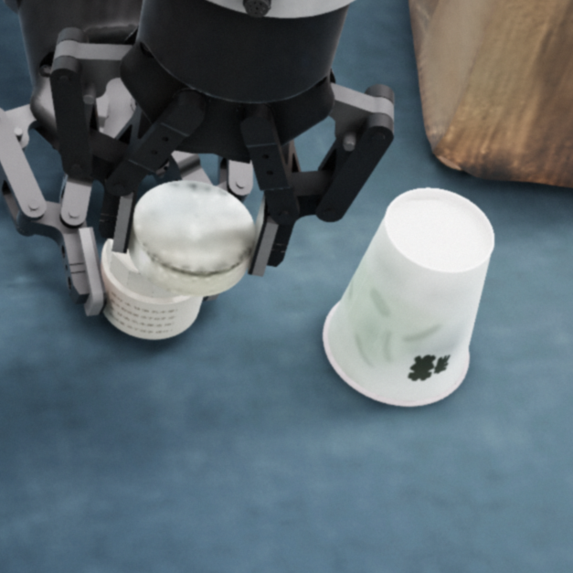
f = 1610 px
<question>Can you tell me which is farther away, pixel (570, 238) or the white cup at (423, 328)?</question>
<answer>pixel (570, 238)</answer>
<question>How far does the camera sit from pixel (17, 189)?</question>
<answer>29.6 inches</answer>
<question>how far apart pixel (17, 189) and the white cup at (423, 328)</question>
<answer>7.8 inches</answer>
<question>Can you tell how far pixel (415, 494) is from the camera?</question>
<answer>29.1 inches</answer>
